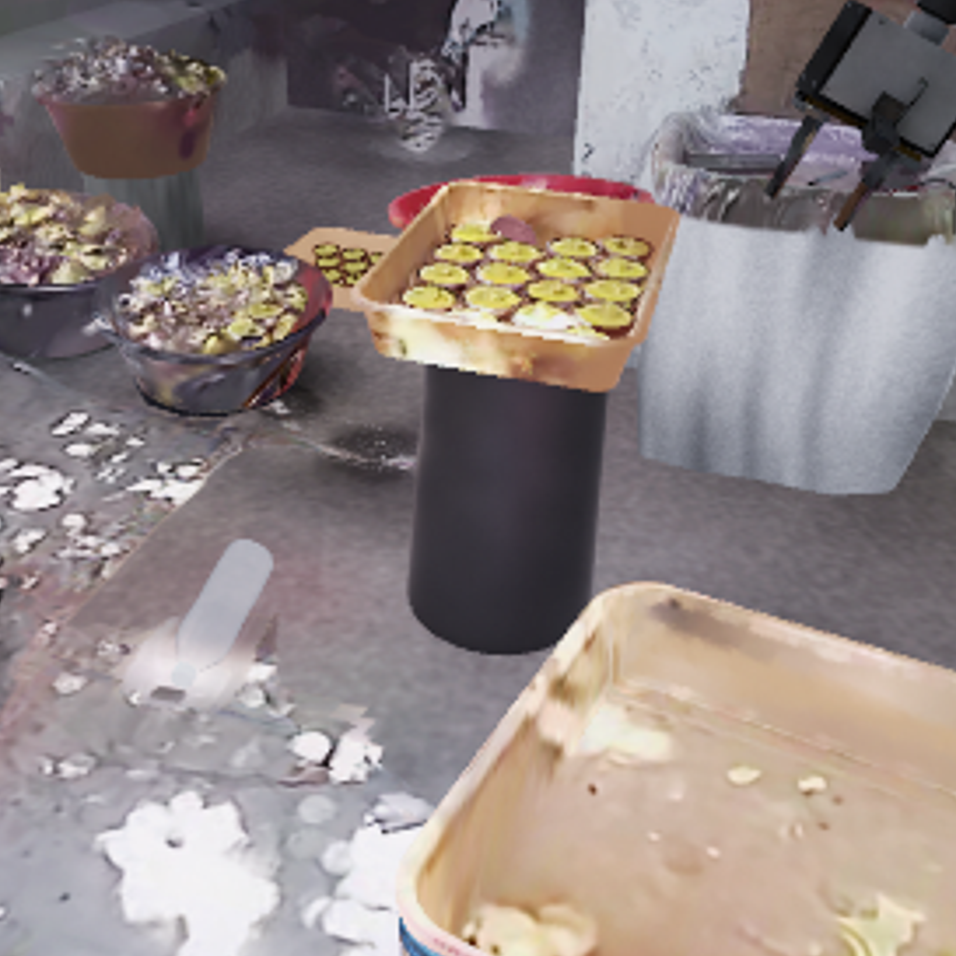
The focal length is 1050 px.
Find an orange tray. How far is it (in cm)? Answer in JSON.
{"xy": [485, 351], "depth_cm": 111.2}
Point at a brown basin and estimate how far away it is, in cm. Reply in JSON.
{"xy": [134, 138], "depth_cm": 229.8}
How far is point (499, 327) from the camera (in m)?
1.07
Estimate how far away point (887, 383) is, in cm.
159.6
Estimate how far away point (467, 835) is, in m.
0.58
